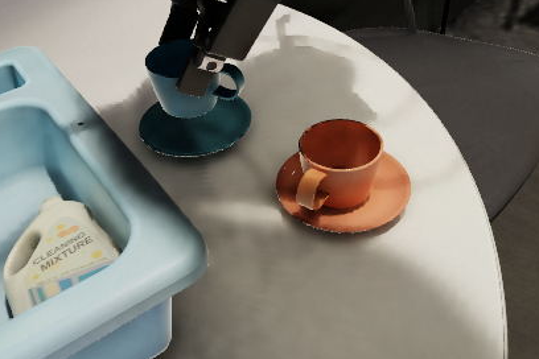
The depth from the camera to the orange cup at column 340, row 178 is 37.0 cm.
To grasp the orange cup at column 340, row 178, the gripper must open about 5.2 cm.
